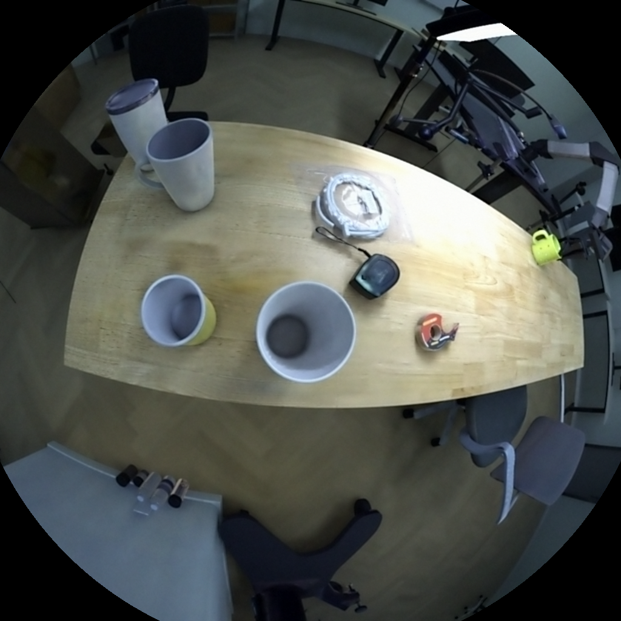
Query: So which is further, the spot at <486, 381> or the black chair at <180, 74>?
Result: the black chair at <180, 74>
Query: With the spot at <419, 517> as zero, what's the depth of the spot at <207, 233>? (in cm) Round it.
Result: about -71 centimetres
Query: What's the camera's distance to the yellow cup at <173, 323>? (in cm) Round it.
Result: about 29 centimetres
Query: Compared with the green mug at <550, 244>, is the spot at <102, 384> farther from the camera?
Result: yes
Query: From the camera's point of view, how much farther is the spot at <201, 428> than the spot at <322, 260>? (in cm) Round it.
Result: about 52 centimetres
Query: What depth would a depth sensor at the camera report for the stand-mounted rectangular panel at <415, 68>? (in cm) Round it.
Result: about 25 centimetres
